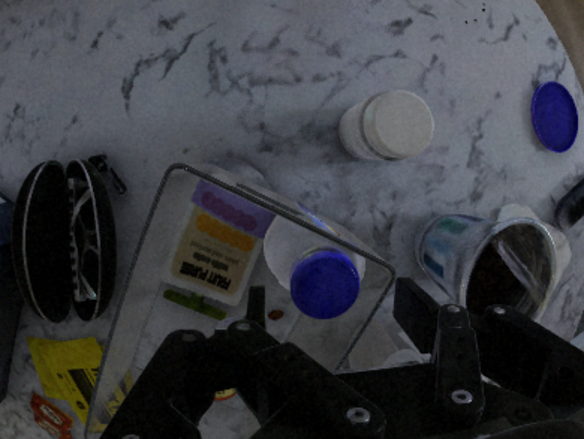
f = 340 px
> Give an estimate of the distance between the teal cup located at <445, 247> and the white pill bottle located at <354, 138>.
11.6 cm
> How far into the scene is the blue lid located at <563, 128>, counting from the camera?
32.5 cm
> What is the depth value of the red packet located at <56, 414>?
34.2 cm
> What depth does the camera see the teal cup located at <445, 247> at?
26.3 cm
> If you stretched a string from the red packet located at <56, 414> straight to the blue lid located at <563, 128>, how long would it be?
76.9 cm
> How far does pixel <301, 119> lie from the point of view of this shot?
30.8 cm
